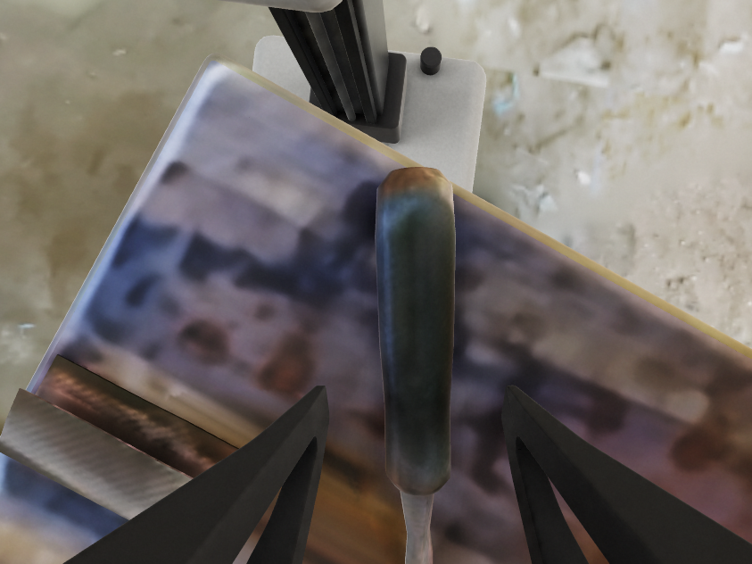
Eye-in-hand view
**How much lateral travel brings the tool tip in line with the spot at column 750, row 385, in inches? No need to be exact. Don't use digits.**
five inches to the right

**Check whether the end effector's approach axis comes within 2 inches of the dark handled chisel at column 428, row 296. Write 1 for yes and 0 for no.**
1

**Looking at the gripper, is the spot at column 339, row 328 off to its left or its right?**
left

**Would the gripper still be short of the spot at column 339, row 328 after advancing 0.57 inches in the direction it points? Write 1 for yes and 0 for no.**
1

